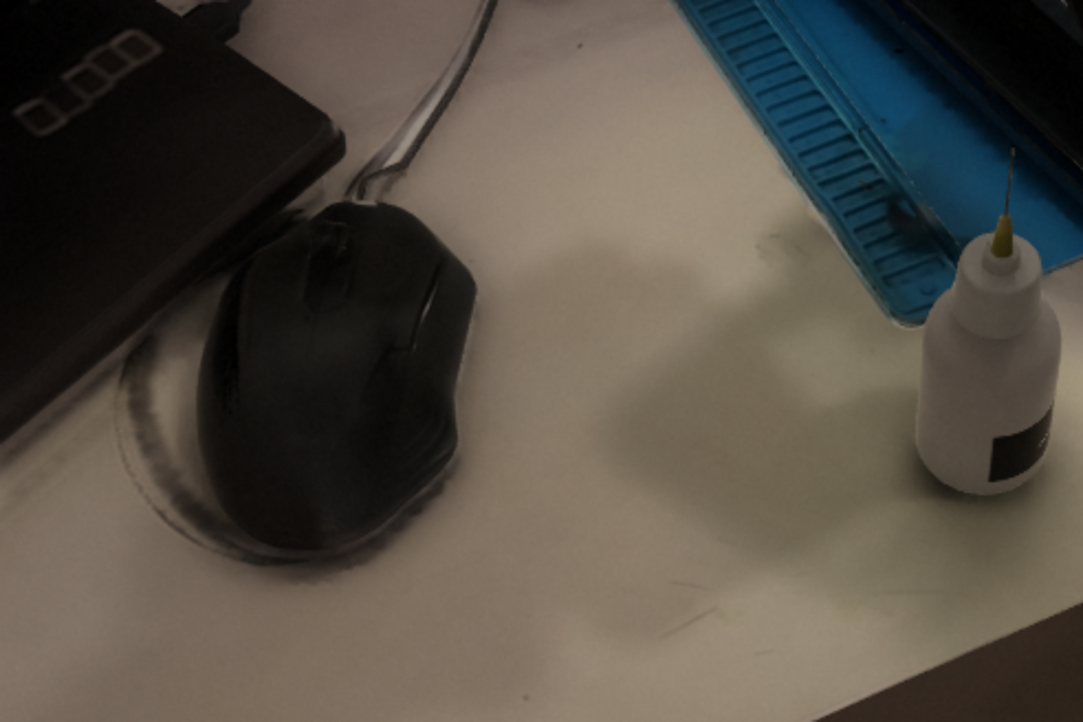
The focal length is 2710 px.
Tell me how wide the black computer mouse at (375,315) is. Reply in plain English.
The black computer mouse at (375,315) is roughly 69 millimetres across.

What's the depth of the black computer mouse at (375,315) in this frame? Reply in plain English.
In camera coordinates, the black computer mouse at (375,315) has a depth of 726 millimetres.

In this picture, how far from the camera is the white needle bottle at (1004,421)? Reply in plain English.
The z-distance from the camera to the white needle bottle at (1004,421) is 696 millimetres.

